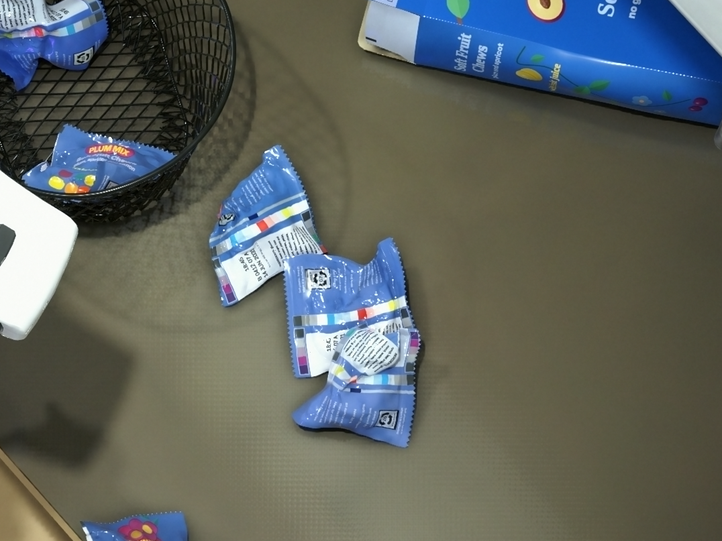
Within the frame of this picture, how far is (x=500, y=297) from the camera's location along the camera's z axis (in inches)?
66.85

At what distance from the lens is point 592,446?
65.83 inches

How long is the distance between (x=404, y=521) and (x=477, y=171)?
8.52 inches

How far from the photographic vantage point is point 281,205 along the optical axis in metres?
1.69

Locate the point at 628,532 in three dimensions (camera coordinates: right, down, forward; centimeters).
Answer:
(15.2, 14.9, 165.7)

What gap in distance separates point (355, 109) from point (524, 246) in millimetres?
131

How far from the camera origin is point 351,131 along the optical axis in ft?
5.67

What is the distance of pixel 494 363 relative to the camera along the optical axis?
1.69 metres

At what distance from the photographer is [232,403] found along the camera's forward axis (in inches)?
65.89

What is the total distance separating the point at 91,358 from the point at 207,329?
0.07 meters

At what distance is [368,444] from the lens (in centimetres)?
166.9

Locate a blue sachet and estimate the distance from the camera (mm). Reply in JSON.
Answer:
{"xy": [269, 233], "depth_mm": 1682}

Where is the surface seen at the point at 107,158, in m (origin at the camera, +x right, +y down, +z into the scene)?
(-0.147, -0.065, 1.684)

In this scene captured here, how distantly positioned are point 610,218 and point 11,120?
359mm

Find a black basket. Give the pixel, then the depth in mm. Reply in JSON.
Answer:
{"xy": [165, 183], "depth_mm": 1673}

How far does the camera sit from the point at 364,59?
68.54 inches
